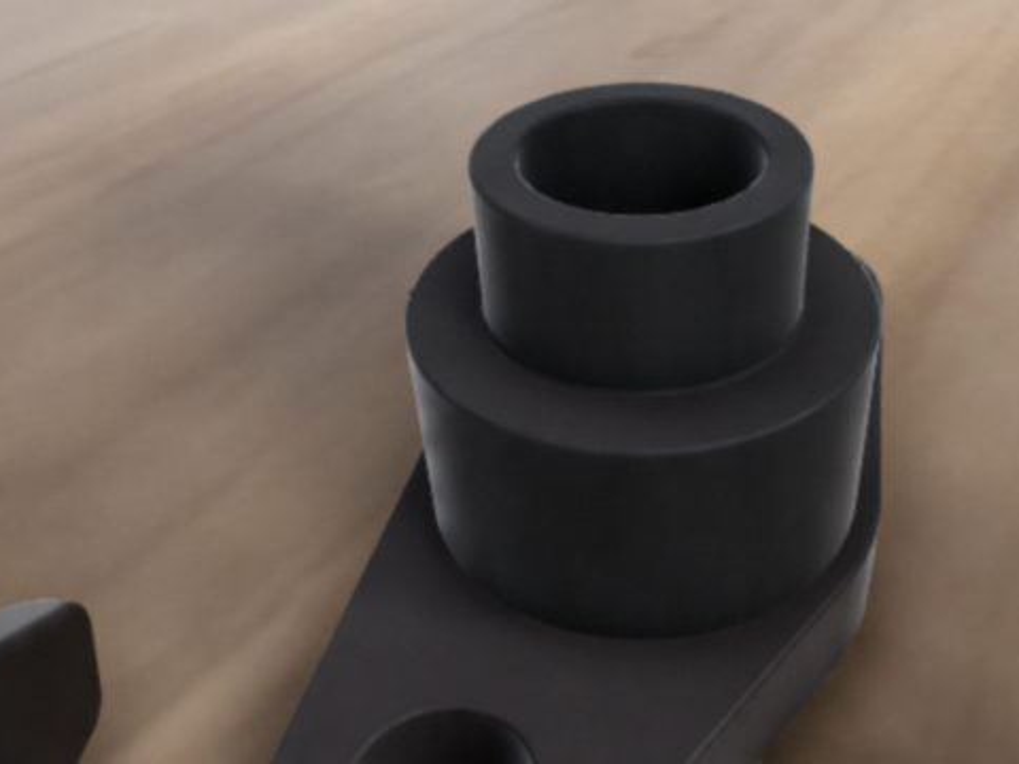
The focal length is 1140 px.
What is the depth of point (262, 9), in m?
0.264
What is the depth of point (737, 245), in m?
0.088
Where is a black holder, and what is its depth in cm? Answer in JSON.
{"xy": [618, 245], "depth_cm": 8.6}
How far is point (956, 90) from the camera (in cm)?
22.8
